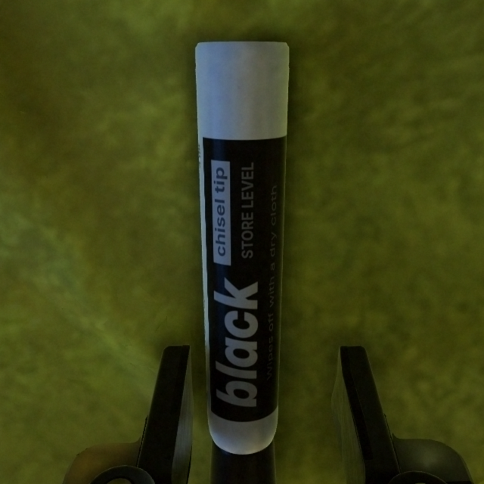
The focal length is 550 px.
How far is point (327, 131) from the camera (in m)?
0.125
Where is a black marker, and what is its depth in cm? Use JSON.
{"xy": [243, 148], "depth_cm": 10.4}
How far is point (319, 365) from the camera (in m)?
0.143
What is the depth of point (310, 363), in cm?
14.3
